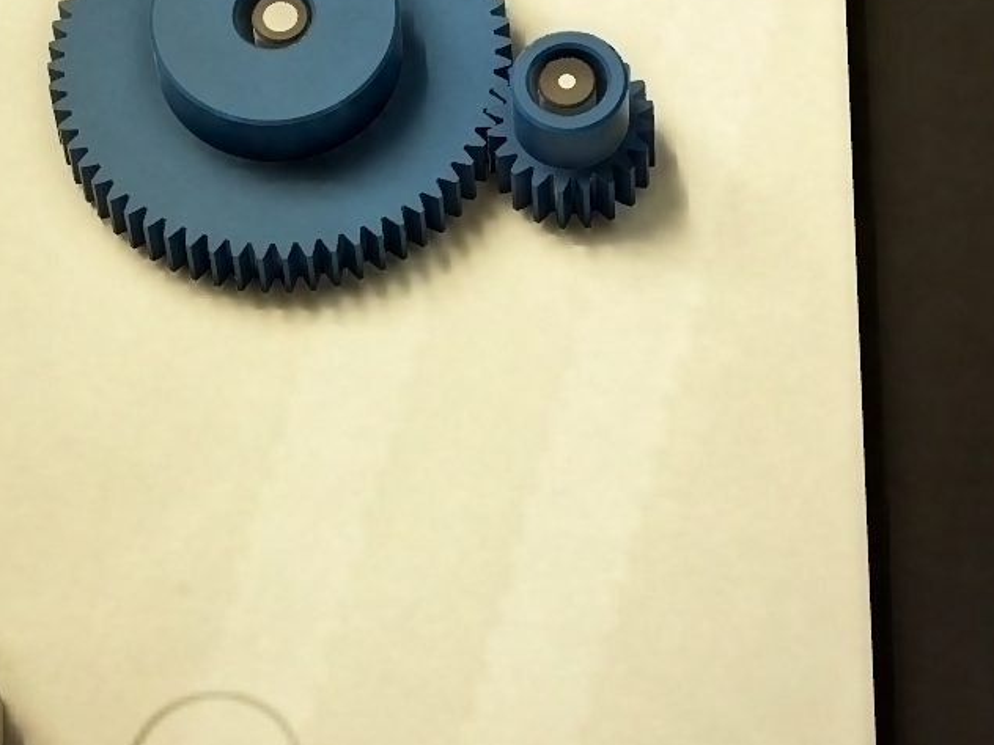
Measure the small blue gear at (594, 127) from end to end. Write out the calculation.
Actual size ≈ 2.2 cm
Edges: (487, 133), (654, 125)
Size in pixels = √((654 − 487)² + (133 − 125)²) = 167 px
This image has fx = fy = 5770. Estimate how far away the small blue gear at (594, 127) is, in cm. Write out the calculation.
Depth = focal length × actual size ÷ size in pixels = 5770 × 2.2 ÷ 167 = 76.0 cm
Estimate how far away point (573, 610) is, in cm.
74.6
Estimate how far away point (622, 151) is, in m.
0.766
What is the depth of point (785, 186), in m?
0.775
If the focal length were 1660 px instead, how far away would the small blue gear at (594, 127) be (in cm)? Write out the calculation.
Depth = focal length × actual size ÷ size in pixels = 1660 × 2.2 ÷ 167 = 21.9 cm
